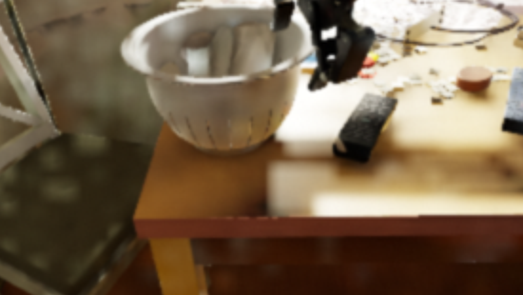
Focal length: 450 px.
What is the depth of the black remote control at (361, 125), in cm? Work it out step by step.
Physical size ~ 5.5 cm
Edges: (348, 118), (380, 135)
Size in the image = sqrt((380 - 348)**2 + (135 - 118)**2) = 36 px
Depth = focal length * physical size / size in the image = 450 * 5.5 / 36 = 68.8 cm
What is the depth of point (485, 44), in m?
0.927
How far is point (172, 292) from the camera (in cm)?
67.1
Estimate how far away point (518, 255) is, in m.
0.606
